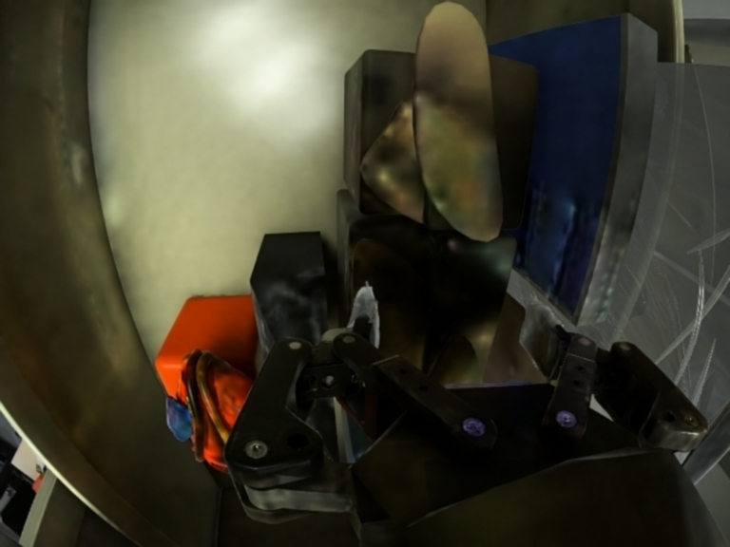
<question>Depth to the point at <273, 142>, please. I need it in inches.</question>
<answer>It's about 8.7 in away.</answer>
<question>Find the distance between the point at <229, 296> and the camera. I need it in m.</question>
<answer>Looks like 0.261 m.</answer>
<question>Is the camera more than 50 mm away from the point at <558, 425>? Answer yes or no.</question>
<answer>Yes.</answer>
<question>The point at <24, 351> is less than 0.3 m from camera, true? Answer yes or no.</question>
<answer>Yes.</answer>
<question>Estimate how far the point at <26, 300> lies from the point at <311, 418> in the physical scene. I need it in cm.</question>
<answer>They're about 18.9 cm apart.</answer>
